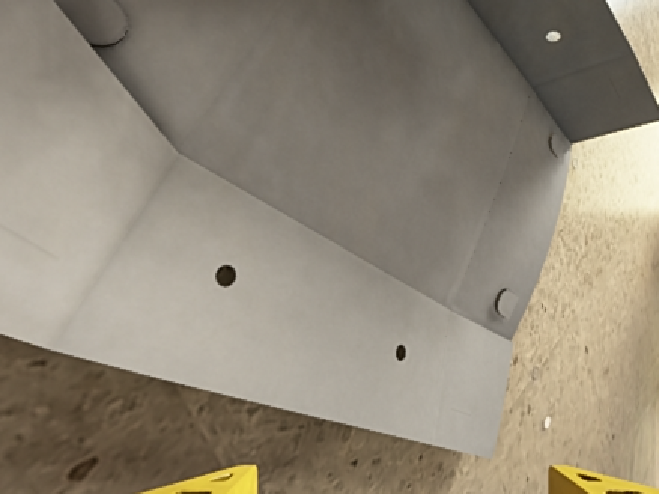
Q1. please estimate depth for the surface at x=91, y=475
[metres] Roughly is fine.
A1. 0.17 metres

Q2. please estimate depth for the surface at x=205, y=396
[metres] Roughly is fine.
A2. 0.19 metres

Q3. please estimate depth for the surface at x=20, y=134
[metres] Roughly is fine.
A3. 0.11 metres

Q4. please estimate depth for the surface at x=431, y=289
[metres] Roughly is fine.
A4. 0.25 metres

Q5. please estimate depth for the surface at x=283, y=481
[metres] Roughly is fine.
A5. 0.22 metres

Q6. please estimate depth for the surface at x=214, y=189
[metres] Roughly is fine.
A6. 0.17 metres

